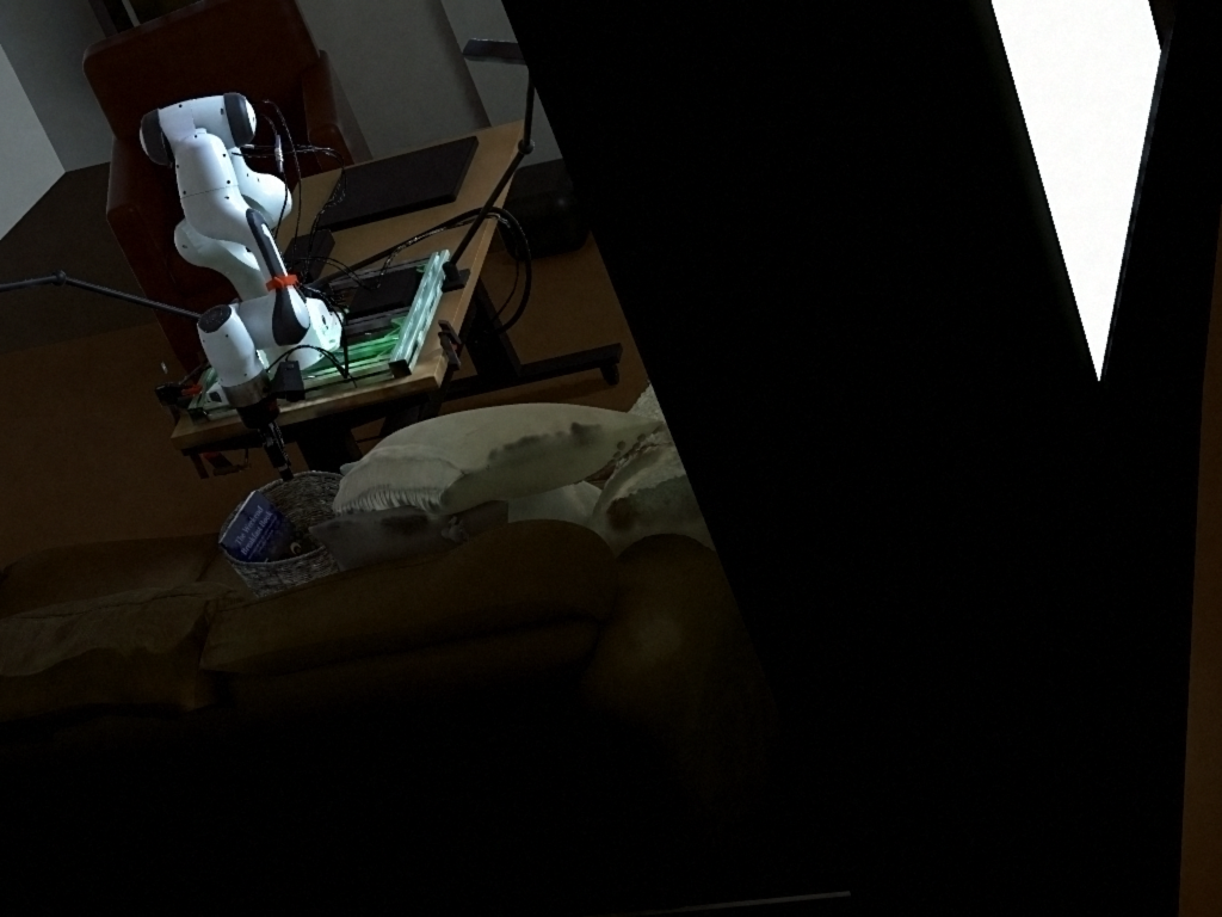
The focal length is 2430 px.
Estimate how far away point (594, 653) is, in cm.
395.1
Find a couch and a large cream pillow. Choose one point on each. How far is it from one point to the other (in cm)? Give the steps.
Couch: at (563, 577), depth ~ 389.6 cm
Large cream pillow: at (425, 450), depth ~ 414.2 cm
Offset in the image plane ~ 31.6 cm
Depth offset = 414.2 - 389.6 = 24.6 cm
Straight-line distance = sqrt(offset in the image plane**2 + depth offset**2) = sqrt(31.6**2 + 24.6**2) = 40.0 cm
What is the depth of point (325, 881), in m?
4.403
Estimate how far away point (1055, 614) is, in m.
3.708
